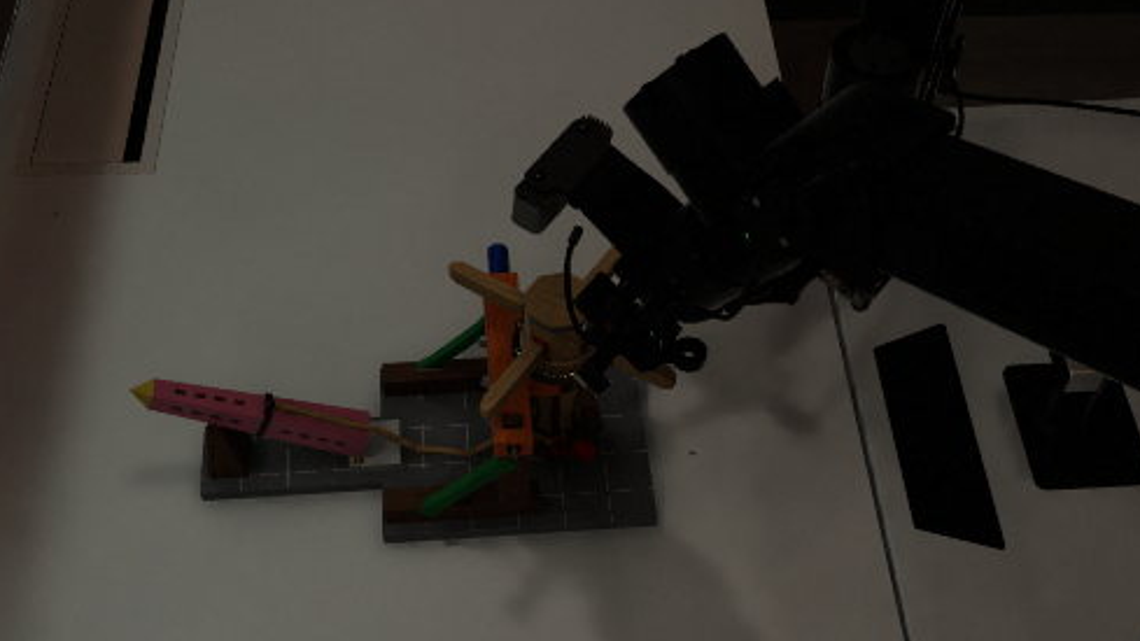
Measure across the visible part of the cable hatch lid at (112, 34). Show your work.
True size ≈ 7.9 cm
Edges: (65, 25), (144, 41)
Size in the image = √((144 − 65)² + (41 − 25)²) = 81 px
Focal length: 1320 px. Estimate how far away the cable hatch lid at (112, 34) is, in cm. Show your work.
Distance = focal length × true size ÷ size in the image = 1320 × 7.9 ÷ 81 = 128.7 cm
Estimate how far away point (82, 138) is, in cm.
113.7
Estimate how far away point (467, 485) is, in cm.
87.6
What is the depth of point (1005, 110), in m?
1.16
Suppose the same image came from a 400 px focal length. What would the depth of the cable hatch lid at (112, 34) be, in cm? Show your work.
Distance = focal length × true size ÷ size in the image = 400 × 7.9 ÷ 81 = 39.0 cm
